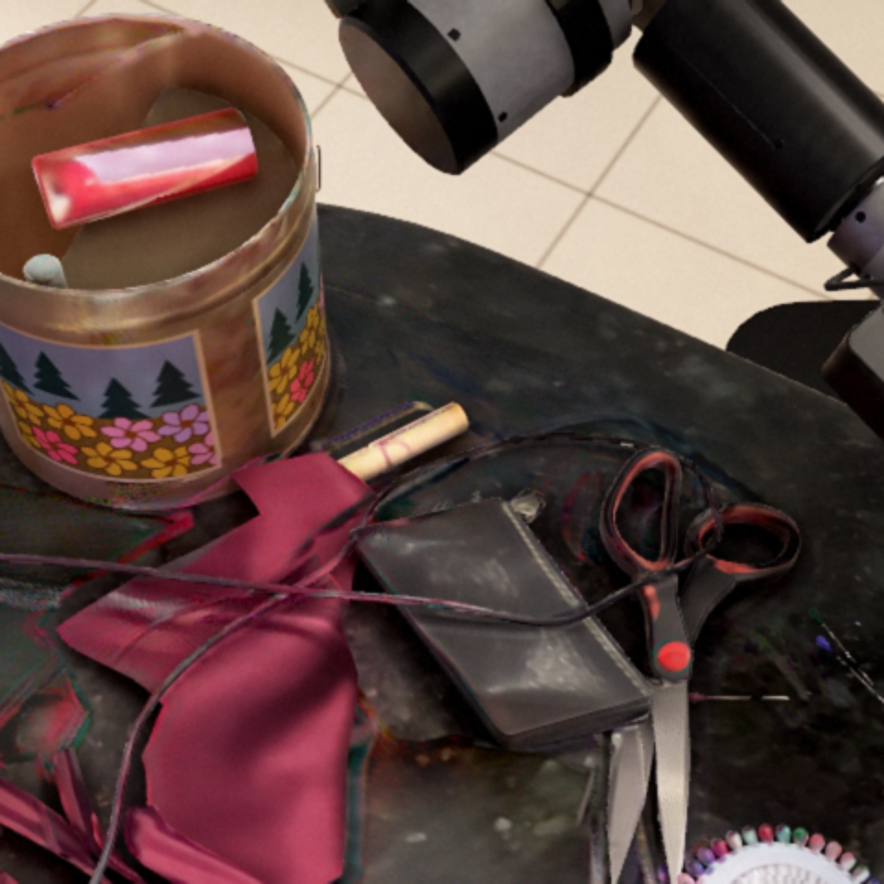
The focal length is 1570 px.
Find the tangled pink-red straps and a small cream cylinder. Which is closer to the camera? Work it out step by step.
Tangled pink-red straps: at (80, 842), depth: about 55.2 cm
Small cream cylinder: at (380, 453), depth: about 65.3 cm
Comparison: 55.2 < 65.3
Closer to the camera: tangled pink-red straps
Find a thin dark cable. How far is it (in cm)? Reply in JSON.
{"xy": [214, 639], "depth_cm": 58.7}
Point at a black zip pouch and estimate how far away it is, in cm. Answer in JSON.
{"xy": [516, 667], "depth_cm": 58.9}
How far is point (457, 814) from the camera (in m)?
0.579
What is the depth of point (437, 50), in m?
0.503
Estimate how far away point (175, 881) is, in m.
0.541
